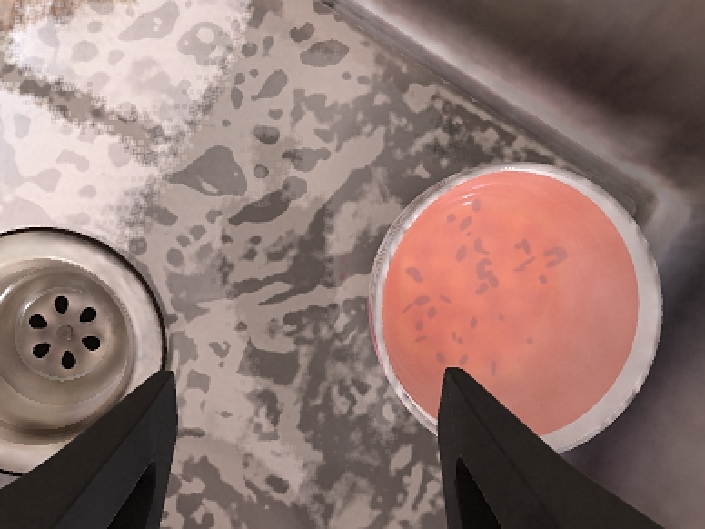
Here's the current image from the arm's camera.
distance, fingertips to the small bowl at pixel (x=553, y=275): 8.3 in.
distance, fingertips to the spot at pixel (x=77, y=404): 9.9 in.
distance, fingertips to the spot at pixel (x=589, y=109): 8.3 in.
